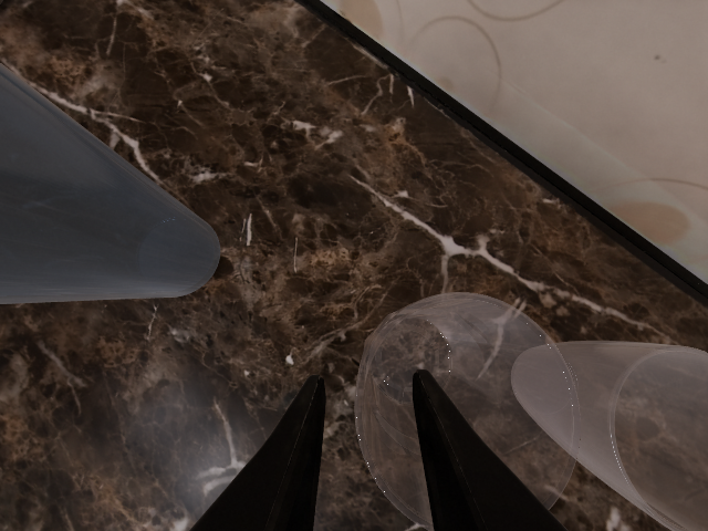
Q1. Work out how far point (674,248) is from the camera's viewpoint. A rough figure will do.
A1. about 22 cm

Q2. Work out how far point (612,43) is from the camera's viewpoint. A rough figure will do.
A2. about 16 cm

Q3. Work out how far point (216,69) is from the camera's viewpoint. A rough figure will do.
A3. about 21 cm

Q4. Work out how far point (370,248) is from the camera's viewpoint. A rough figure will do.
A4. about 19 cm

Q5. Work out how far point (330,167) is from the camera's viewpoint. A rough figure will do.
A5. about 20 cm

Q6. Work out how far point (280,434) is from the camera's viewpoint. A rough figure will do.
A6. about 6 cm

